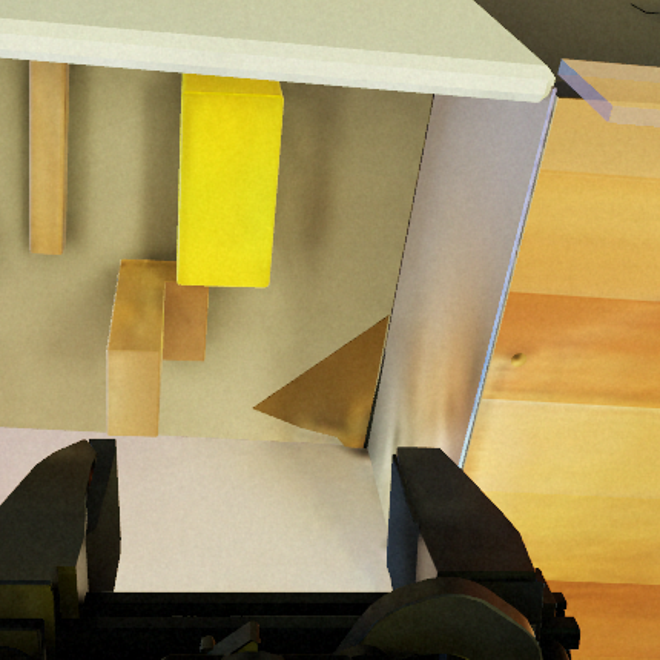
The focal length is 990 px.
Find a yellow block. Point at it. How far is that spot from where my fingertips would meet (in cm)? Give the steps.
Where the fingertips would meet: pixel (252, 494), depth ≈ 19.6 cm
Yellow block: pixel (217, 180), depth ≈ 28.2 cm
Ahead = object depth - fingertip depth = 28.2 - 19.6 = 8.6 cm
Right of the fingertips ≈ -1.0 cm
Down from the fingertips ≈ -7.2 cm
Straight-line distance = √(ahead² + right² + down²) = √(8.6² + (-1.0)² + (-7.2)²) = 11.3 cm
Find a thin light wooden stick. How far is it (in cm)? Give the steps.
Pixel: (40, 86)
Edge pixels: (29, 157), (67, 157)
Span in pixels = 67 - 29 = 38 px
True span ≈ 1.1 cm
Distance = focal length × true span / span in pixels = 990 × 1.1 / 38 = 28.7 cm
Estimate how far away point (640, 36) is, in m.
0.348
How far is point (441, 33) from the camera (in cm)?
22.5
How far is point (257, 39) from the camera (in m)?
0.204
